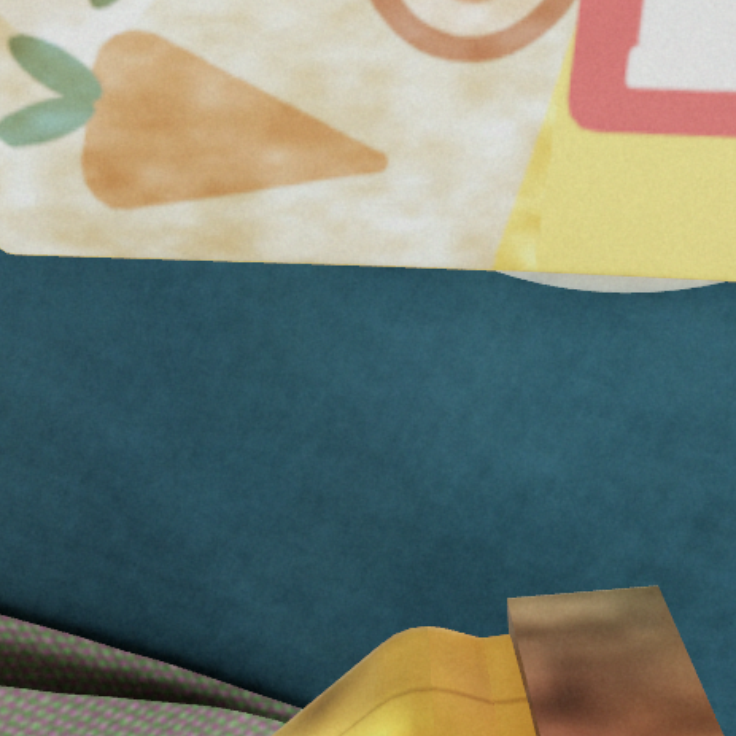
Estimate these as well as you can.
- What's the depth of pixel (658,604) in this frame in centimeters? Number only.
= 13.3
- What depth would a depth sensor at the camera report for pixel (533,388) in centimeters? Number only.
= 26.5
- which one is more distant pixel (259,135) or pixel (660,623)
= pixel (259,135)
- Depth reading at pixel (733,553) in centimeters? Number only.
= 27.6
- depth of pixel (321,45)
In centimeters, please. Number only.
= 16.7
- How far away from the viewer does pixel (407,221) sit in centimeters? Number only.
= 17.3
